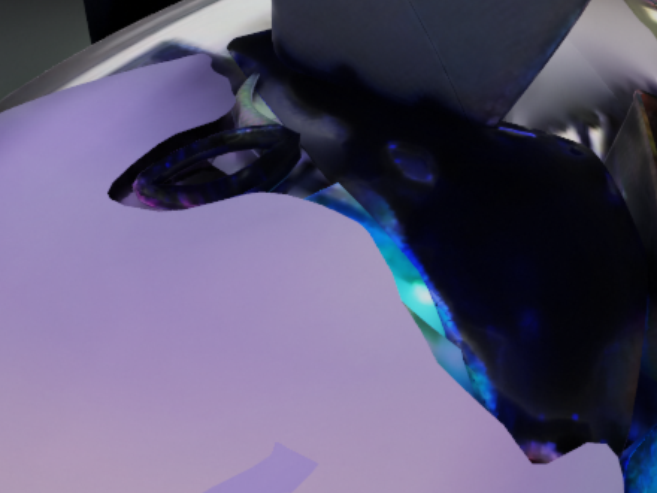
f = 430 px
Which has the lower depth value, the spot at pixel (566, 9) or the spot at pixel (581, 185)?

the spot at pixel (566, 9)

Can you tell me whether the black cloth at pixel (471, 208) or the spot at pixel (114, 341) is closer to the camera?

the spot at pixel (114, 341)

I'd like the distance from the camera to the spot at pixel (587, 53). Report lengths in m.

0.385 m

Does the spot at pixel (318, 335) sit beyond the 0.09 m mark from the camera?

yes

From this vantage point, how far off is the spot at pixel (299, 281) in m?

0.145 m

